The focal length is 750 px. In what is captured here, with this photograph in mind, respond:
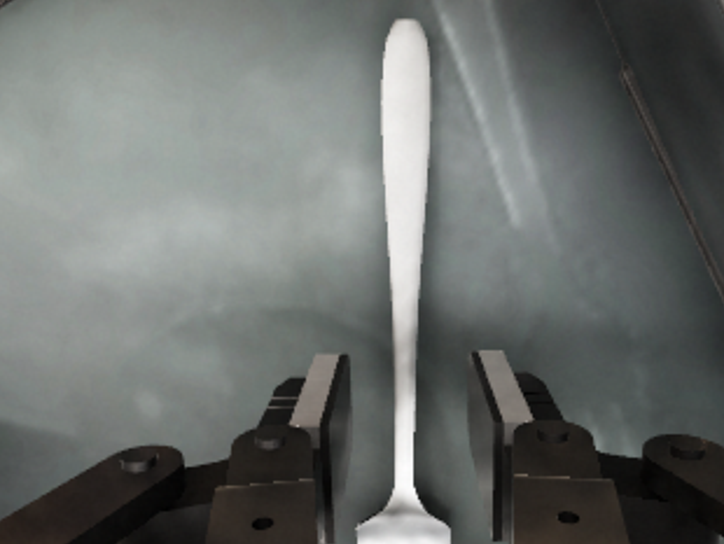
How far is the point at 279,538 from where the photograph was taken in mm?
80

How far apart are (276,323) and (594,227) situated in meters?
0.081

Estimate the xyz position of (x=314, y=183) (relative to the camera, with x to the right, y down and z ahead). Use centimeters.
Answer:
(-1.1, -2.1, 17.8)

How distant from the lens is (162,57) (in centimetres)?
17.3

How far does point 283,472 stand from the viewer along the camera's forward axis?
104 millimetres

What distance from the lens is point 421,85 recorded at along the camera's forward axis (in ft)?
0.551

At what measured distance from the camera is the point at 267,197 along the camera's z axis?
0.588ft

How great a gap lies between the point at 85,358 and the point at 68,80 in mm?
67

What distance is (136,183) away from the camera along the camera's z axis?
0.180 meters

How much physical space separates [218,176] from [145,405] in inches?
2.45

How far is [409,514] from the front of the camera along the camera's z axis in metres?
0.187

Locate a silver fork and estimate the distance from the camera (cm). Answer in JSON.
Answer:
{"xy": [409, 524], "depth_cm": 18.8}

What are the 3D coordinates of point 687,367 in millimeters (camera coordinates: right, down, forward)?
(82, 24, 182)

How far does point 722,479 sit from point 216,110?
0.131m

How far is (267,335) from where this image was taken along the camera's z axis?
0.614ft
